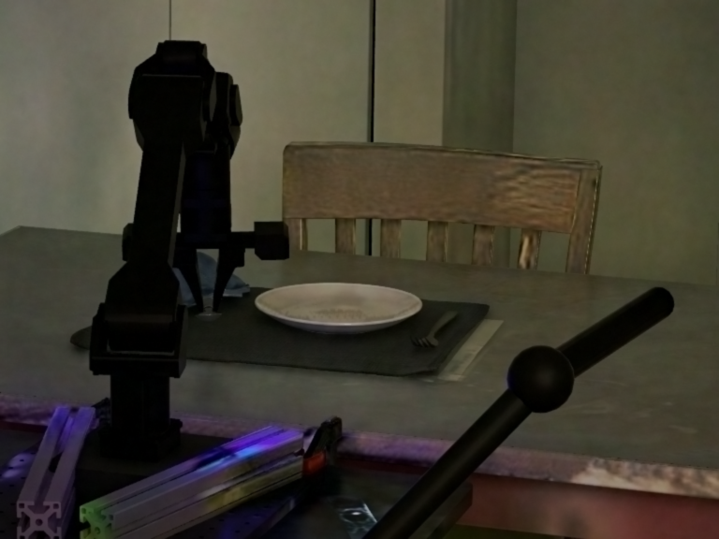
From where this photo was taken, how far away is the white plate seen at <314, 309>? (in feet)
10.6ft.
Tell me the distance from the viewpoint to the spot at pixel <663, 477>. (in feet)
8.9ft.
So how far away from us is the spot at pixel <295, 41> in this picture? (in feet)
15.9ft.
